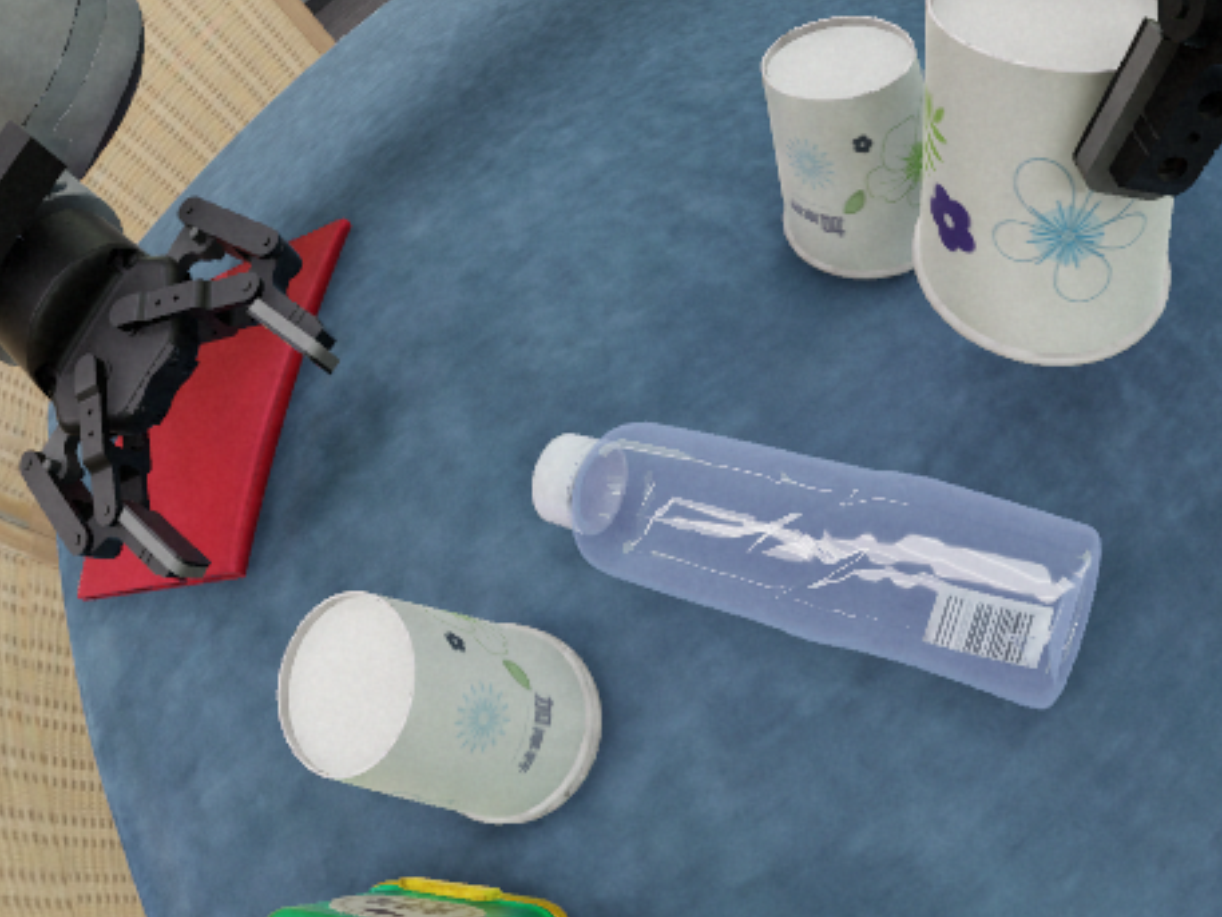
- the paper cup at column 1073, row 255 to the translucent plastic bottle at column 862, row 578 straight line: 3.8in.
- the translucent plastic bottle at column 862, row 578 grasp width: 2.0in.
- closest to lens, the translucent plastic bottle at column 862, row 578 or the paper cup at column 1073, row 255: The paper cup.
